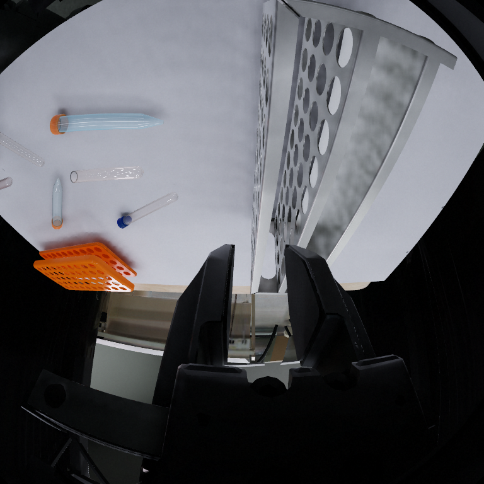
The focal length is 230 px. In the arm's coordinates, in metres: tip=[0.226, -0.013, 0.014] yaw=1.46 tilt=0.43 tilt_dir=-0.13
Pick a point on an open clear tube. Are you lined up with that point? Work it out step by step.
Open clear tube: pixel (82, 176)
Where the gripper would land: (261, 203)
Error right in the picture ≈ -0.198 m
Error up in the picture ≈ -0.048 m (as if seen from straight overhead; perspective puts the point's pixel above the landing spot)
Picture right, in the arm's axes = (cos(yaw), sin(yaw)) = (cos(1.46), sin(1.46)) = (0.111, 0.994)
Picture up, in the arm's axes = (-sin(yaw), cos(yaw)) = (-0.994, 0.111)
Move = error right * picture right + error up * picture up = -0.198 * (0.111, 0.994) + (-0.048) * (-0.994, 0.111) = (0.026, -0.202) m
Target = tip + move = (0.226, -0.013) + (0.026, -0.202) = (0.252, -0.215) m
Length of the move = sqrt(0.026^2 + (-0.202)^2) = 0.204 m
Lined up (within 0.02 m)? 0.204 >= 0.02, so no
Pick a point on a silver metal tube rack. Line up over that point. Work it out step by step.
Silver metal tube rack: pixel (365, 140)
Where the gripper would land: (261, 203)
Error right in the picture ≈ 0.058 m
Error up in the picture ≈ 0.035 m
Picture right, in the arm's axes = (cos(yaw), sin(yaw)) = (cos(1.46), sin(1.46)) = (0.111, 0.994)
Picture up, in the arm's axes = (-sin(yaw), cos(yaw)) = (-0.994, 0.111)
Move = error right * picture right + error up * picture up = 0.058 * (0.111, 0.994) + 0.035 * (-0.994, 0.111) = (-0.028, 0.062) m
Target = tip + move = (0.226, -0.013) + (-0.028, 0.062) = (0.198, 0.049) m
Length of the move = sqrt((-0.028)^2 + 0.062^2) = 0.068 m
Lined up before the move (within 0.02 m)? 0.068 >= 0.02, so no
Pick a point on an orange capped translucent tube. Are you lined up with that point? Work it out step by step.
Orange capped translucent tube: pixel (56, 204)
Where the gripper would land: (261, 203)
Error right in the picture ≈ -0.277 m
Error up in the picture ≈ -0.092 m
Picture right, in the arm's axes = (cos(yaw), sin(yaw)) = (cos(1.46), sin(1.46)) = (0.111, 0.994)
Picture up, in the arm's axes = (-sin(yaw), cos(yaw)) = (-0.994, 0.111)
Move = error right * picture right + error up * picture up = -0.277 * (0.111, 0.994) + (-0.092) * (-0.994, 0.111) = (0.061, -0.286) m
Target = tip + move = (0.226, -0.013) + (0.061, -0.286) = (0.287, -0.299) m
Length of the move = sqrt(0.061^2 + (-0.286)^2) = 0.292 m
Lined up (within 0.02 m)? 0.292 >= 0.02, so no
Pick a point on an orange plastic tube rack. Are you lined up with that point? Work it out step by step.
Orange plastic tube rack: pixel (101, 258)
Where the gripper would land: (261, 203)
Error right in the picture ≈ -0.269 m
Error up in the picture ≈ -0.238 m
Picture right, in the arm's axes = (cos(yaw), sin(yaw)) = (cos(1.46), sin(1.46)) = (0.111, 0.994)
Picture up, in the arm's axes = (-sin(yaw), cos(yaw)) = (-0.994, 0.111)
Move = error right * picture right + error up * picture up = -0.269 * (0.111, 0.994) + (-0.238) * (-0.994, 0.111) = (0.207, -0.294) m
Target = tip + move = (0.226, -0.013) + (0.207, -0.294) = (0.433, -0.307) m
Length of the move = sqrt(0.207^2 + (-0.294)^2) = 0.360 m
Lined up (within 0.02 m)? 0.360 >= 0.02, so no
